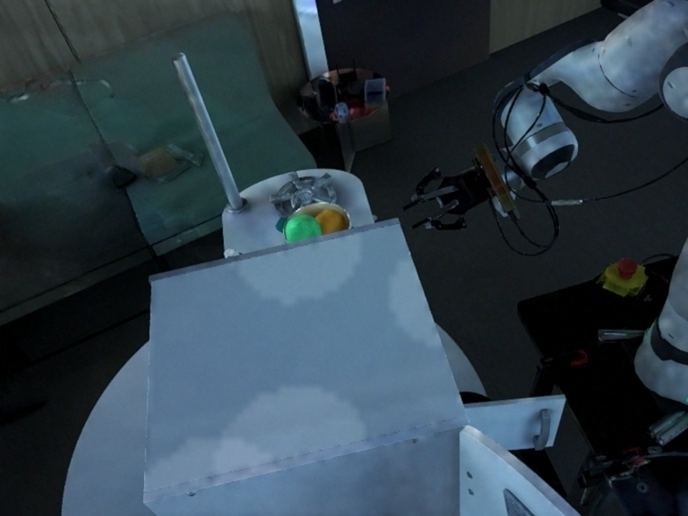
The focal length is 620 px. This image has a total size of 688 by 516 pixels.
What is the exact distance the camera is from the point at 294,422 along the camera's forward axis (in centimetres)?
54.2

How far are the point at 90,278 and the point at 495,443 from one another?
2.30 metres

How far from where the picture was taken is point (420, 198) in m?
1.22

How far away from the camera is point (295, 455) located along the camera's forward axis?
0.52 metres

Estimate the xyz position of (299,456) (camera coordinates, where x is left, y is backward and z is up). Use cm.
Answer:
(3.7, -52.0, -16.7)

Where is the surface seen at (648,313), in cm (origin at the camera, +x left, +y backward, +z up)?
(-66.0, -134.3, -12.0)

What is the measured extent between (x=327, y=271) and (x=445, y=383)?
178mm

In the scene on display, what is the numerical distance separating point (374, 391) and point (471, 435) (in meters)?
0.10

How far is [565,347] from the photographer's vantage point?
1.31m

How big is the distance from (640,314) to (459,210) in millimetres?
486

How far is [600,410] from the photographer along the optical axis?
1.20m

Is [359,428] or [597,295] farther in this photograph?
[597,295]

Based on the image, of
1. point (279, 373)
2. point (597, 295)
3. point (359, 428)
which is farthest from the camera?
point (597, 295)

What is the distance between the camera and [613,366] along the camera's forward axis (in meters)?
1.26

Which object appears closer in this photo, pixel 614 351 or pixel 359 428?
pixel 359 428

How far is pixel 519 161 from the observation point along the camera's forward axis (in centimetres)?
118.4

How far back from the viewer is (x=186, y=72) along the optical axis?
1054 millimetres
